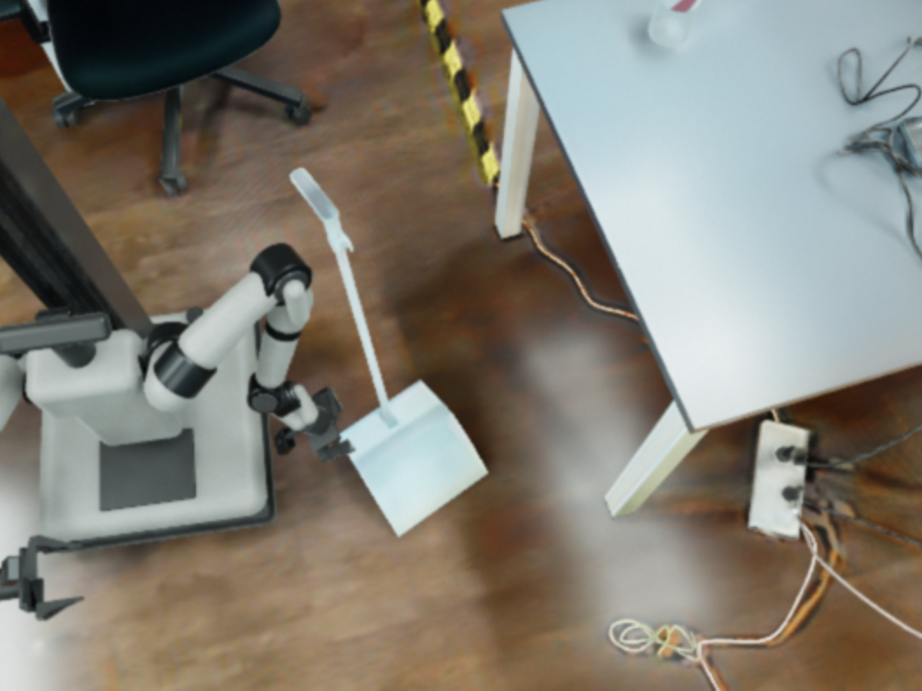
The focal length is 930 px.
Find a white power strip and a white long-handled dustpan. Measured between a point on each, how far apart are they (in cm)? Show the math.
White power strip: at (777, 506), depth ≈ 200.2 cm
White long-handled dustpan: at (424, 443), depth ≈ 213.0 cm
Gap across the image ≈ 76.1 cm
Depth gap = 213.0 - 200.2 = 12.8 cm
Straight-line distance = √(gap across the image² + depth gap²) = √(76.1² + 12.8²) = 77.2 cm
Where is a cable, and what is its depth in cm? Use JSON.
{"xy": [919, 42], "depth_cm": 160.2}
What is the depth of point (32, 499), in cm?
211.9
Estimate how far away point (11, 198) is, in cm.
128.6
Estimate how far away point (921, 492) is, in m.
2.035
